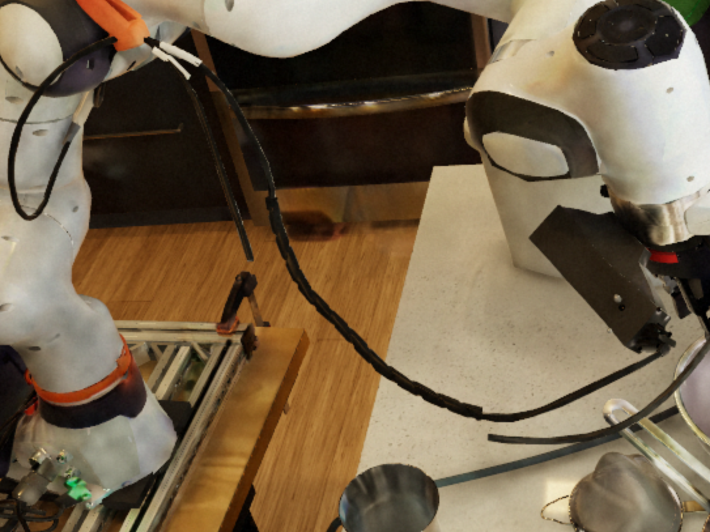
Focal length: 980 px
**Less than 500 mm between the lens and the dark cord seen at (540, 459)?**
nope

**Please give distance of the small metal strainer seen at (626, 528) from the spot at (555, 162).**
367 mm

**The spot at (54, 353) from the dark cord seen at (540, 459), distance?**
541 mm

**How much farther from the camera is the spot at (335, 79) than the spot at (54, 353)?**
1486 mm

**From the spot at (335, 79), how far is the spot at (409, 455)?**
1713 mm

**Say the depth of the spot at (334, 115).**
2579 mm

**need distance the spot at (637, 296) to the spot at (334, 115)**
1934 mm

